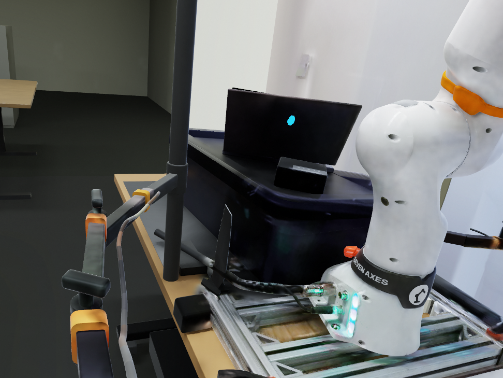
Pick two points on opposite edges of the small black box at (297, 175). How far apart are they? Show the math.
True size ≈ 10.9 cm
Edges: (276, 171), (326, 181)
Size in the image = √((326 - 276)² + (181 - 171)²) = 51 px
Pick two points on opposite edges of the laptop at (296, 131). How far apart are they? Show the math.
True size ≈ 30.3 cm
Edges: (225, 122), (347, 139)
Size in the image = √((347 - 225)² + (139 - 122)²) = 123 px
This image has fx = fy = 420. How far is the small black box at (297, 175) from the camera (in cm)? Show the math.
Depth = focal length · true size / size in the image = 420 · 10.9 / 51 = 89.8 cm
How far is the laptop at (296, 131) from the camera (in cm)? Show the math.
Depth = focal length · true size / size in the image = 420 · 30.3 / 123 = 103.5 cm
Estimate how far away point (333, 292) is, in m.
0.754
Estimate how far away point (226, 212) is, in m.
0.839
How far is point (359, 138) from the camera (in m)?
0.576
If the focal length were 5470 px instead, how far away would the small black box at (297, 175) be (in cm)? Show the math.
Depth = focal length · true size / size in the image = 5470 · 10.9 / 51 = 1169.1 cm
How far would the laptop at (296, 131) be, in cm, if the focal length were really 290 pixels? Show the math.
Depth = focal length · true size / size in the image = 290 · 30.3 / 123 = 71.4 cm
